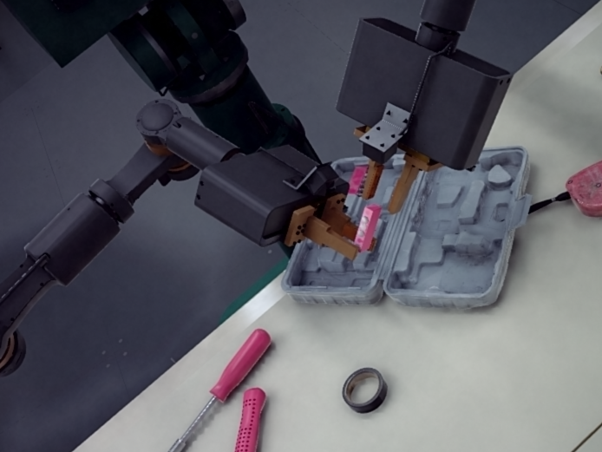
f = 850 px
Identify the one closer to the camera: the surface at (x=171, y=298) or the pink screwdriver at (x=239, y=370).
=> pink screwdriver at (x=239, y=370)
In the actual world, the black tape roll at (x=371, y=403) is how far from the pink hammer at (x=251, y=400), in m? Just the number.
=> 0.130
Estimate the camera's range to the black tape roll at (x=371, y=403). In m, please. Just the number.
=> 0.791
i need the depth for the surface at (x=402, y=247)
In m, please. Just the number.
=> 0.888
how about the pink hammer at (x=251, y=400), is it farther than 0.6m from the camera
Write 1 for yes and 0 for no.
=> 1
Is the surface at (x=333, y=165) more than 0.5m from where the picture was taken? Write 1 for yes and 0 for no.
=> 1
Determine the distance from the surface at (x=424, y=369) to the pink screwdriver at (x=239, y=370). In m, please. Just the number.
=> 0.199
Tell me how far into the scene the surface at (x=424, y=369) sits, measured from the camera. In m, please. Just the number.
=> 0.804
